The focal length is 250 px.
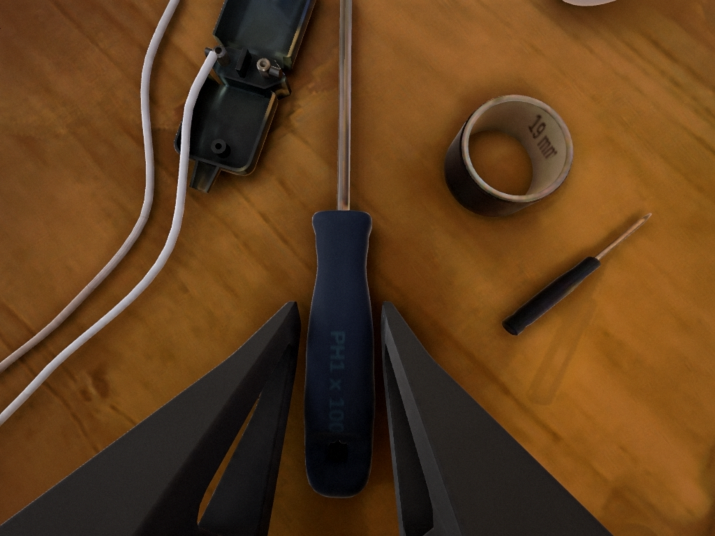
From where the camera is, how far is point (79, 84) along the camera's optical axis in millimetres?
113

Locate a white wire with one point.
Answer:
(145, 77)

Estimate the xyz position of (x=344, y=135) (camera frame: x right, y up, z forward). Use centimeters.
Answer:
(-0.5, 5.2, 9.7)

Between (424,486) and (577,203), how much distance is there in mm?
125

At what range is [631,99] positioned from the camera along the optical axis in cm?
11.2

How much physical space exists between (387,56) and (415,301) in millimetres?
112

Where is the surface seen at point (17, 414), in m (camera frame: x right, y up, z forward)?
(-0.140, -0.060, 0.102)

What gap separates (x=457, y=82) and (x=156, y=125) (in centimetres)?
13.7

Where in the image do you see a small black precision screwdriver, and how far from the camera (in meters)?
(544,304), 0.098 meters

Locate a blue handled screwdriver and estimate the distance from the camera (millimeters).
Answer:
(335,437), 81 millimeters

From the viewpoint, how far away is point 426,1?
0.12m

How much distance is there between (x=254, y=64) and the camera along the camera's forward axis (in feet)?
0.34

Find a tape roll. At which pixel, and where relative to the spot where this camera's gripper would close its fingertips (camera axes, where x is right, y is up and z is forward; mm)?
(554, 140), offset (83, 67, 1)

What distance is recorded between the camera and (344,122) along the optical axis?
0.321 feet

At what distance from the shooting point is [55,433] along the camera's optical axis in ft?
0.33

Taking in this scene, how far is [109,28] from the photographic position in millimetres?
115

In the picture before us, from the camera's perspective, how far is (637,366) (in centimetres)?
10.4

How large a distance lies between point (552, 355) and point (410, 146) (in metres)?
0.11
